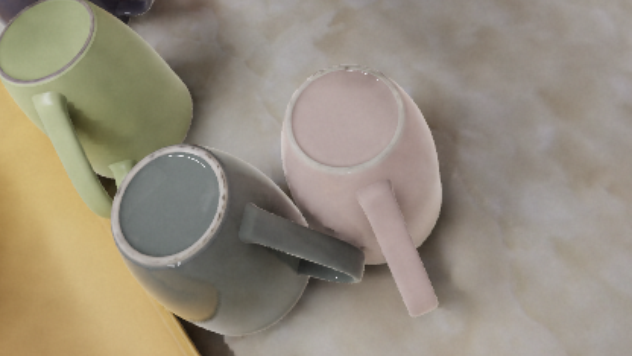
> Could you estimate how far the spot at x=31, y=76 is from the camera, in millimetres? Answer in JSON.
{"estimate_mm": 282}
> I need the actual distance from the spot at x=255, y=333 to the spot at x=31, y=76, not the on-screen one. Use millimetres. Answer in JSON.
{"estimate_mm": 178}
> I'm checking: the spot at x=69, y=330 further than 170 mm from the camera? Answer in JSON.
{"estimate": true}
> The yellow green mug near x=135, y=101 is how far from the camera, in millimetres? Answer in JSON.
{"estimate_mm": 316}
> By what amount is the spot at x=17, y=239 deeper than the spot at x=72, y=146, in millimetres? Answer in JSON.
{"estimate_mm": 72}
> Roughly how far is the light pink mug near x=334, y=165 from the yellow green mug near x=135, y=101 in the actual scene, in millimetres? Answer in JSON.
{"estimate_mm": 143}
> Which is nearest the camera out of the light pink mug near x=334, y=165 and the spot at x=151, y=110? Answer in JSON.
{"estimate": "light pink mug near x=334, y=165"}
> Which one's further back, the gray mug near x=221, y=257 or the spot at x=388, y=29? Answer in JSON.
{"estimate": "spot at x=388, y=29"}
